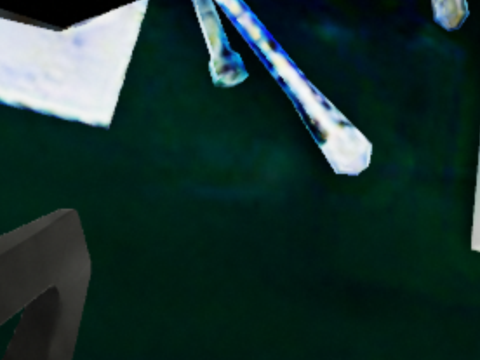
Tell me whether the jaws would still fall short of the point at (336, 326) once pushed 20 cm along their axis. No.
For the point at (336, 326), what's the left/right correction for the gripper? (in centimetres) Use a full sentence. For the fingers to line up with the point at (336, 326), the hand should shift 0.5 cm right.
